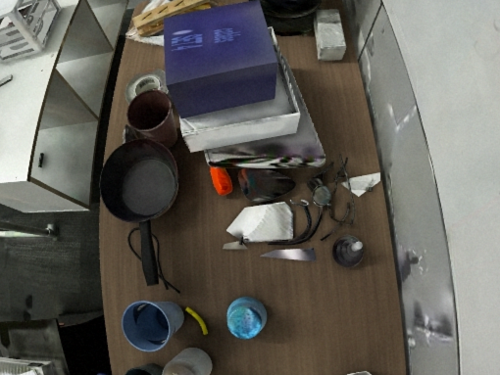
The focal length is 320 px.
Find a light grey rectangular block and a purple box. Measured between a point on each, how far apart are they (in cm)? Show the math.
Light grey rectangular block: pixel (325, 35), depth ≈ 74.2 cm
Purple box: pixel (219, 76), depth ≈ 45.3 cm
Gap in the image plane ≈ 26.2 cm
Depth gap = 74.2 - 45.3 = 28.9 cm
Total distance = √(gap in the image plane² + depth gap²) = √(26.2² + 28.9²) = 39.0 cm
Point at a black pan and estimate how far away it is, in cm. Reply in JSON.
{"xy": [134, 180], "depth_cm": 61.9}
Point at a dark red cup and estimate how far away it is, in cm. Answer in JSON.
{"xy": [148, 121], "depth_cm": 61.7}
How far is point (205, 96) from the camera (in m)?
0.49
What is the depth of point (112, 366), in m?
0.48
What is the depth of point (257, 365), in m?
0.52
